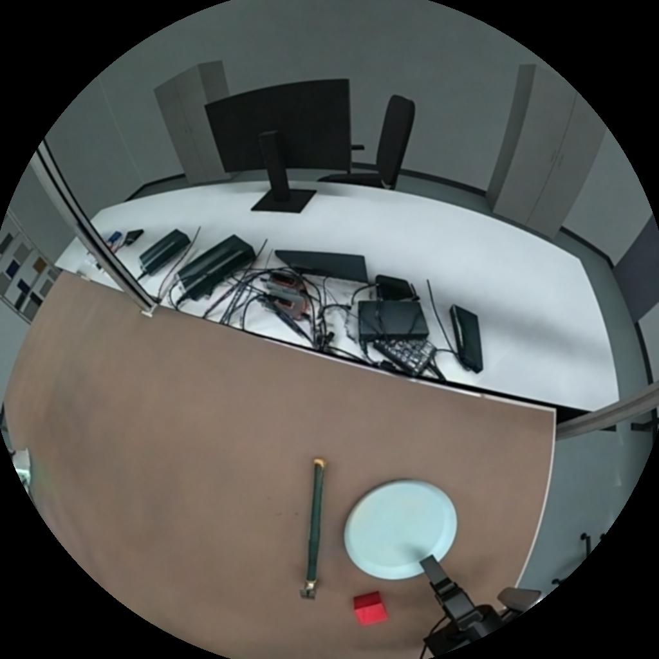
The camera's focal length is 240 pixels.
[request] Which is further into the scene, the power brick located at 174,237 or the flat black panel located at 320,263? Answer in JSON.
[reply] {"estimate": "power brick"}
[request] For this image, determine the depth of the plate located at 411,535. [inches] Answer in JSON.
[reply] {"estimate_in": 9.2}
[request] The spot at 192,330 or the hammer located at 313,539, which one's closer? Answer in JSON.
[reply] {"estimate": "hammer located at 313,539"}
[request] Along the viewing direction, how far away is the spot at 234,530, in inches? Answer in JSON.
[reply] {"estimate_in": 12.5}
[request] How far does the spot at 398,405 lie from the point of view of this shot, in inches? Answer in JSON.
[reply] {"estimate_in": 17.1}
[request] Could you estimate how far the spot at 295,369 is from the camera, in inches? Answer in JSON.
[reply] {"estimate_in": 19.1}
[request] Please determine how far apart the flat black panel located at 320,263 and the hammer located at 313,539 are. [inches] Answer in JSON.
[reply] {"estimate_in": 24.4}
